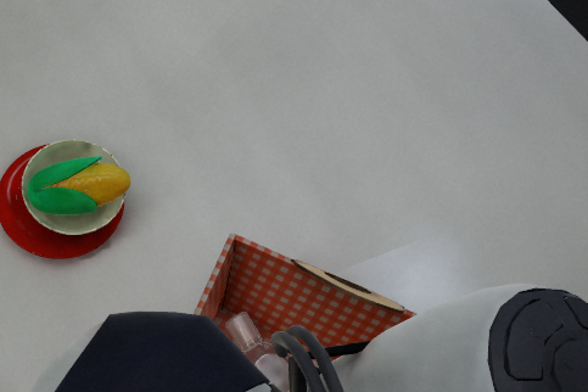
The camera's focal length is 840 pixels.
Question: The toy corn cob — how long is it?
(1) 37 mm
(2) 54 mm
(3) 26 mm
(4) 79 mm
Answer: (4)

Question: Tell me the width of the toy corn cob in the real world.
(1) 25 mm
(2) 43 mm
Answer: (2)

